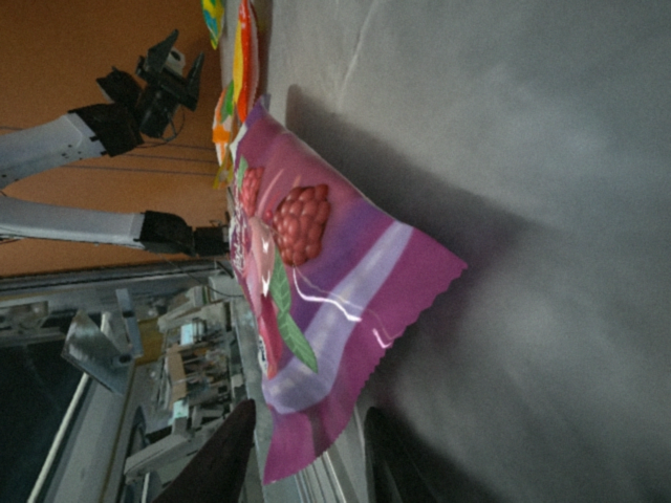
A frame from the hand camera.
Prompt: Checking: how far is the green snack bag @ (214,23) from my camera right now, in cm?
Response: around 36.1 cm

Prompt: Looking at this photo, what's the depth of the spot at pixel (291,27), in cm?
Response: around 12.9 cm

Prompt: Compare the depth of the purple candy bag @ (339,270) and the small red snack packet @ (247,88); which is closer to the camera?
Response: the purple candy bag

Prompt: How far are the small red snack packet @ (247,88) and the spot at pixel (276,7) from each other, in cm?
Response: around 5.3 cm

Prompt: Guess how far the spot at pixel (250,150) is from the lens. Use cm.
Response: around 9.8 cm

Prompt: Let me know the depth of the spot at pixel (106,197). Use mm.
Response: around 612 mm

